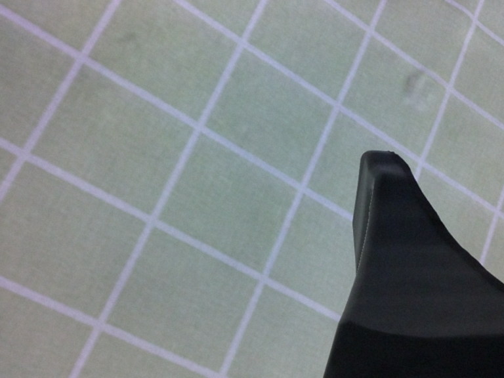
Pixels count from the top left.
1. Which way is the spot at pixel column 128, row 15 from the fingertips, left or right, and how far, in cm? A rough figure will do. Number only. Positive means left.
+8
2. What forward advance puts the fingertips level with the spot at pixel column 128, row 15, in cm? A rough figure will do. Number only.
10
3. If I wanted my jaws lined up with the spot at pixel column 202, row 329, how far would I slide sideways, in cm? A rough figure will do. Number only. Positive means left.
+6
